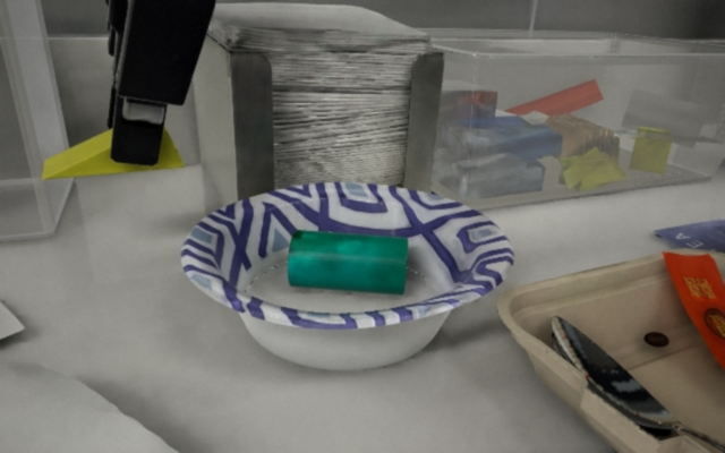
[request] Find the depth of the surface at x=427, y=147. Tell me briefly.
[reply] That's 360 millimetres.
[request] Find the depth of the surface at x=537, y=7. Tell me briefly.
[reply] That's 558 millimetres.
[request] Find the depth of the green cylindrical block at x=351, y=272. Tell me briefly.
[reply] That's 262 millimetres.
[request] Find the depth of the surface at x=702, y=0. Tell me briefly.
[reply] That's 643 millimetres.
[request] Find the depth of the napkins at x=301, y=25. Tell me briefly.
[reply] That's 311 millimetres.
[request] Find the depth of the surface at x=446, y=304. Tell me briefly.
[reply] That's 191 millimetres.
[request] What depth does the camera see the surface at x=20, y=384 at? Tell me briefly.
[reply] 175 millimetres.
[request] How much distance separates the camera from the surface at x=250, y=212? Tell me briefly.
[reply] It's about 283 millimetres away.
